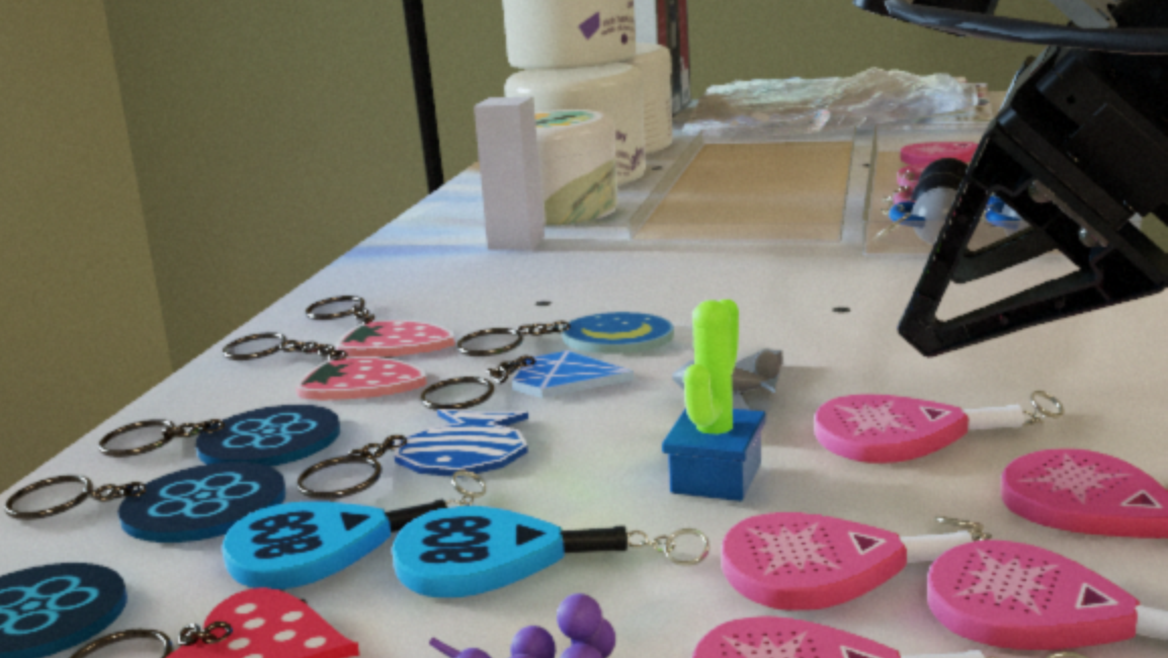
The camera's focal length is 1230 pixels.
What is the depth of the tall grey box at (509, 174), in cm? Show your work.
True span ≈ 8.2 cm
Edge pixels: (503, 97), (516, 248)
Span in pixels = √((516 − 503)² + (248 − 97)²) = 152 px
Depth = focal length × true span ÷ span in pixels = 1230 × 8.2 ÷ 152 = 66.4 cm
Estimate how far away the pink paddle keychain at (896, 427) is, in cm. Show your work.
True span ≈ 7.2 cm
Edge pixels: (813, 430), (1022, 425)
Span in pixels = √((1022 − 813)² + (430 − 425)²) = 209 px
Depth = focal length × true span ÷ span in pixels = 1230 × 7.2 ÷ 209 = 42.4 cm
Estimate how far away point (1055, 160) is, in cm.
34.9
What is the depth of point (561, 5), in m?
0.800
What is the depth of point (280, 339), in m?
0.566
